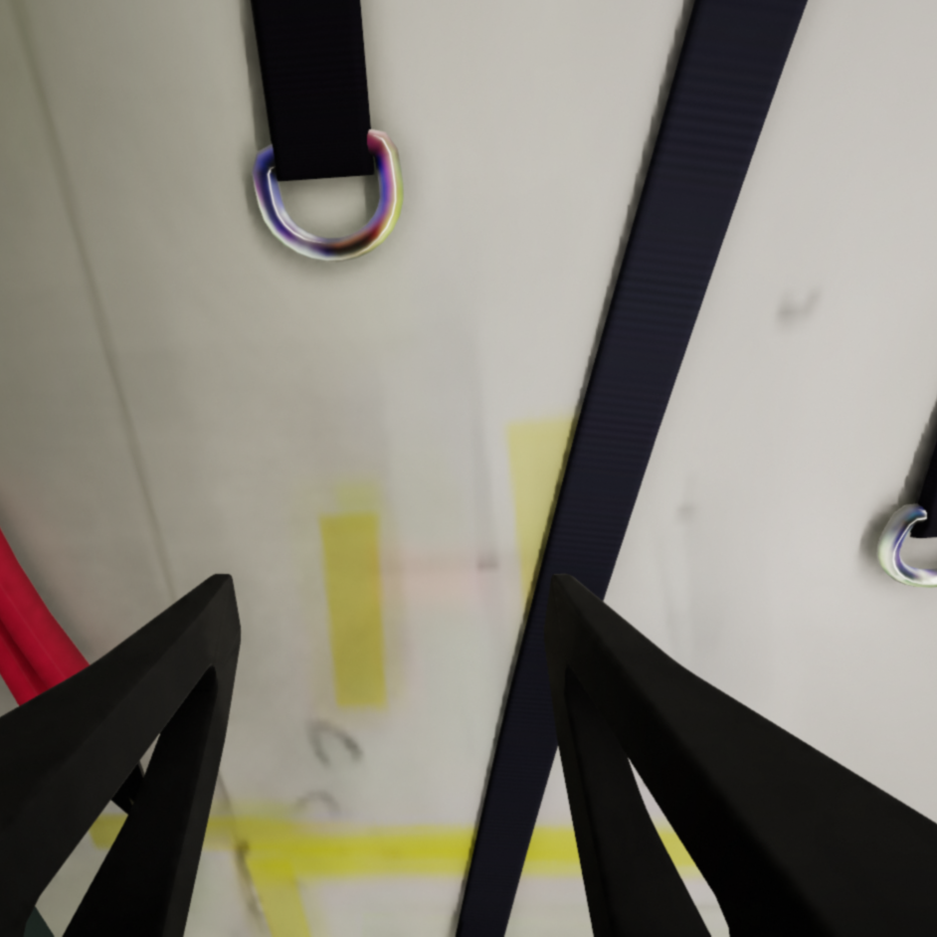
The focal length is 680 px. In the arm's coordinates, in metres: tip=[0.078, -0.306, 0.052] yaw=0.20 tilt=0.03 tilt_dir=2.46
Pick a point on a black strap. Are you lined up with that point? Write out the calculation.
Black strap: at (321, 135)
Spot straight below the gripper: (398, 485)
Offset right in the image ~ -0.012 m
Offset up in the image ~ 0.069 m
Image right, in the arm's axes = (cos(yaw), sin(yaw)) = (cos(0.20), sin(0.20)) = (0.980, 0.199)
Image up, in the arm's axes = (-sin(yaw), cos(yaw)) = (-0.199, 0.980)
Move = offset right * image right + offset up * image up = -0.012 * (0.980, 0.199) + 0.069 * (-0.199, 0.980) = (-0.025, 0.065) m
New position = tip + move = (0.078, -0.306) + (-0.025, 0.065) = (0.053, -0.241) m
Distance to move = sqrt((-0.025)**2 + 0.065**2) = 0.070 m
Lined up (within 0.02 m)? 0.070 >= 0.02, so no
